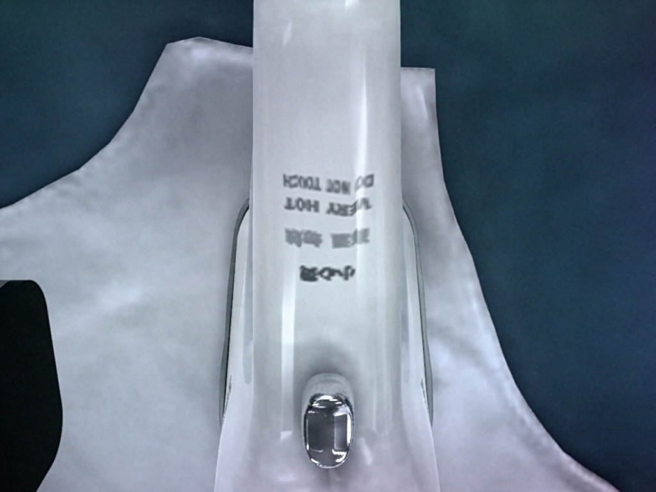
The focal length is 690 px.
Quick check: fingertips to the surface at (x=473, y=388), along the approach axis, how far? 0.146 metres.
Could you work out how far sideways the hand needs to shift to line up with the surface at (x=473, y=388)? 0.048 metres right.
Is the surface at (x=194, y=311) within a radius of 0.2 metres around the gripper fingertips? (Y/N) Y.
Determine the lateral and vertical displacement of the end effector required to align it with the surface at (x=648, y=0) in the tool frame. 0.091 metres right / 0.036 metres up.
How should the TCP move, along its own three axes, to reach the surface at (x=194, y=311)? 0.050 metres left / 0.064 metres down / 0.145 metres forward.
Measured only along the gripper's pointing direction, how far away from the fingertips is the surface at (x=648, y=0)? 0.149 metres.
